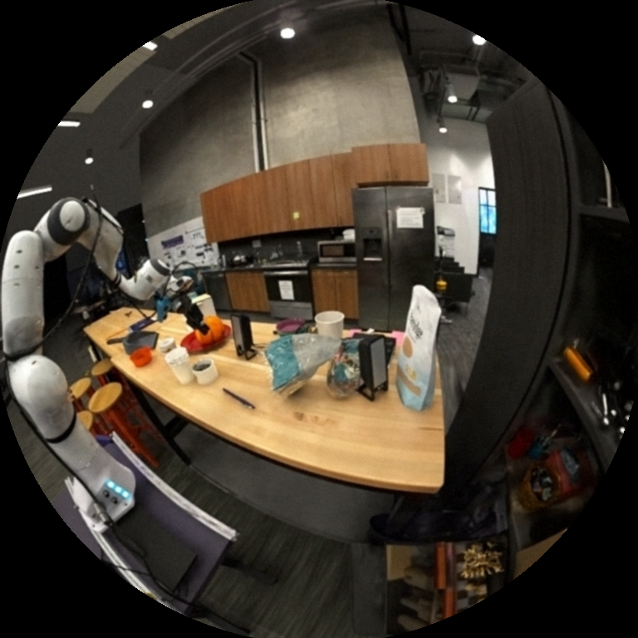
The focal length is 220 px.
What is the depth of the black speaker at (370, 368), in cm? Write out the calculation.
Actual size: about 7.1 cm
Edge pixels: (359, 368), (387, 368)
Size in pixels = 387 - 359 = 28 px
Distance = focal length * actual size / size in pixels = 220 * 7.1 / 28 = 55.8 cm
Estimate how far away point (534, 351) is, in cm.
43.4
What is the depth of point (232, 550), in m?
0.716
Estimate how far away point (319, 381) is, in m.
0.640
